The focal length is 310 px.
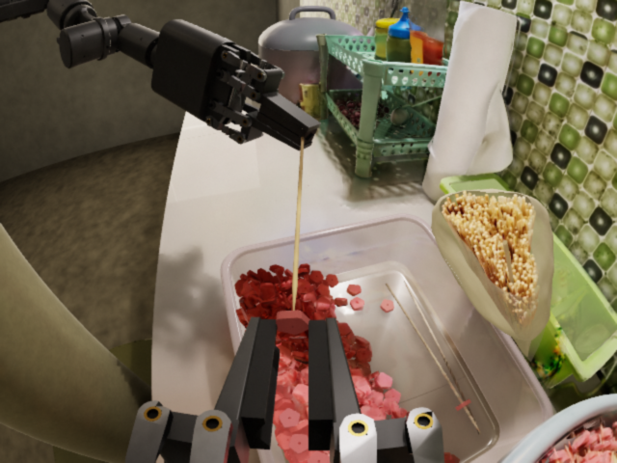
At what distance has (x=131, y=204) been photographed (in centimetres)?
167.7

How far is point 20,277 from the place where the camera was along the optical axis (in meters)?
0.167

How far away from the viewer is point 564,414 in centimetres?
14.1

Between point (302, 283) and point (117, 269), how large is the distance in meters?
1.382

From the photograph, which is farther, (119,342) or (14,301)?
(119,342)

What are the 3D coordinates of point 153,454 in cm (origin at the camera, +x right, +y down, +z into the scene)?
(-4.3, 6.2, 6.3)

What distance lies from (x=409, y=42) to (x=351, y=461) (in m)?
0.564

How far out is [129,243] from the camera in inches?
56.89

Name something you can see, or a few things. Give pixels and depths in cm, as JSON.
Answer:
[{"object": "red hexagonal chunk", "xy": [300, 322], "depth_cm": 12.9}, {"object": "white paper towel roll", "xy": [453, 149], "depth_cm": 40.8}, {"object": "wooden stick", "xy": [297, 261], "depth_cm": 16.0}, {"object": "mint green rack", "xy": [372, 68], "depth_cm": 38.2}]

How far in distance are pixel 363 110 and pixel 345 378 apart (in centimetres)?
41.3

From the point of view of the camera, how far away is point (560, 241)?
30.8 centimetres

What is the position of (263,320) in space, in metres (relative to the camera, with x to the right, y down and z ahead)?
(-0.020, 0.040, 0.133)

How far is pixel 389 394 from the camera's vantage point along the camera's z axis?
0.253 metres

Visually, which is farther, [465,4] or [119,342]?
[119,342]

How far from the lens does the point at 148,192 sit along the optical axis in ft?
5.790

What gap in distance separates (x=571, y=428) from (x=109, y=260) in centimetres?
171.7

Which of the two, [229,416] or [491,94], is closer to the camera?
[229,416]

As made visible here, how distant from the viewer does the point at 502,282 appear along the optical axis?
0.167m
